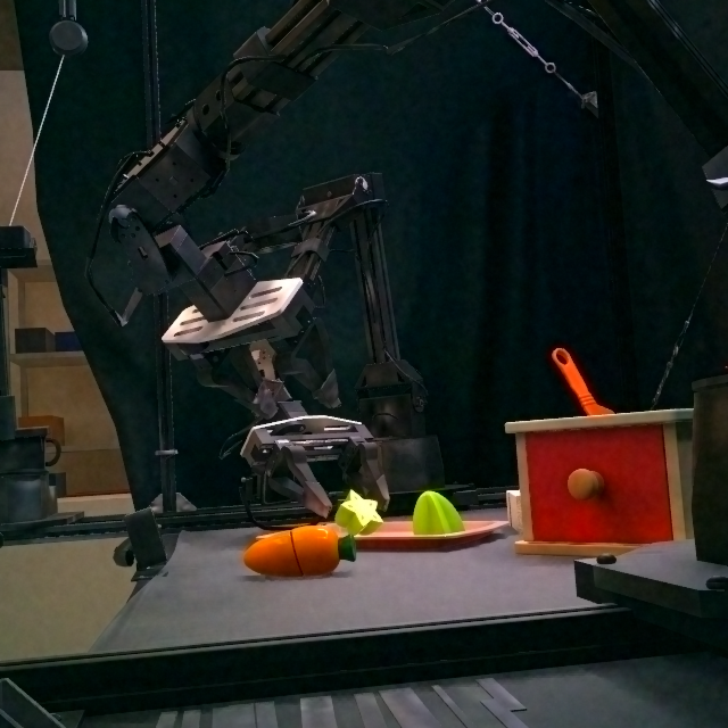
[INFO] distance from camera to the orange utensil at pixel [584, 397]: 101.5 centimeters
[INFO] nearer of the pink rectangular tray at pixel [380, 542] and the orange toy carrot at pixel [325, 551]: the orange toy carrot
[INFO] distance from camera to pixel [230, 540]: 101.1 centimeters
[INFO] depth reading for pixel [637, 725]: 29.0 centimeters
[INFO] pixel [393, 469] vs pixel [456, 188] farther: pixel [456, 188]
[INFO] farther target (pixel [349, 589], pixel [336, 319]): pixel [336, 319]
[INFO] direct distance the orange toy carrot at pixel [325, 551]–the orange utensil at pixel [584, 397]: 44.9 centimeters
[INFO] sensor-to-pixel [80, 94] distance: 143.9 centimeters
